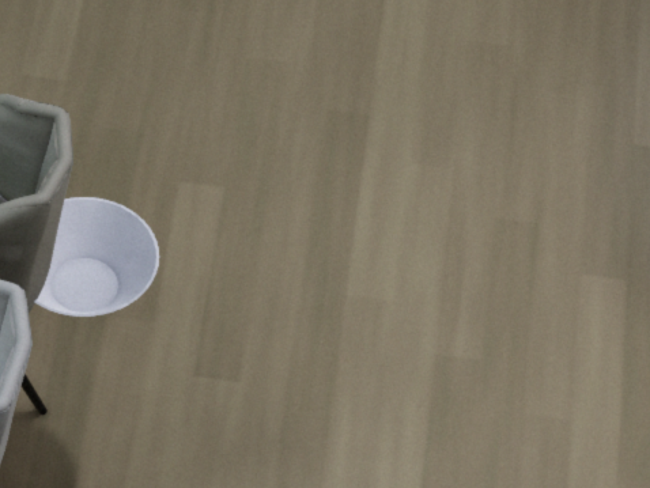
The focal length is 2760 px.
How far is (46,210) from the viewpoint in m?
4.178

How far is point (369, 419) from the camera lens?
5.066 m

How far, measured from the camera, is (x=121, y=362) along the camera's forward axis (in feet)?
16.758

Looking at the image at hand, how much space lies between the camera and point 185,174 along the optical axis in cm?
539.4

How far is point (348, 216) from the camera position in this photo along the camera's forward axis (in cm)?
535.7

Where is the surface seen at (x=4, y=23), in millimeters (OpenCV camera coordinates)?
(-652, -449, 5607)

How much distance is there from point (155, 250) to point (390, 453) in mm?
710

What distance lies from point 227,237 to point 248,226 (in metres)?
0.048

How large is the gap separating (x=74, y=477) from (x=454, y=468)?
69.1 centimetres

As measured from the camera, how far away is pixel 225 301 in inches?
205.16

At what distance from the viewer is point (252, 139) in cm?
546.1

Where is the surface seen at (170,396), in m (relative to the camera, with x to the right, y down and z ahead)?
(-0.284, 0.281, 5.068)

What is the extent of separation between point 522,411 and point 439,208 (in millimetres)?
493

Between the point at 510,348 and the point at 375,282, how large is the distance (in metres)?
0.290

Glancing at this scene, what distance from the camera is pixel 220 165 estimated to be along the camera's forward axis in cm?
541.5

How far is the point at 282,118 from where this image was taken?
18.041 feet

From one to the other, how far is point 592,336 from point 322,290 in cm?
51.6

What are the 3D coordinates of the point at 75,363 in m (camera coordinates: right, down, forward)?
(-0.463, 0.222, 5.099)
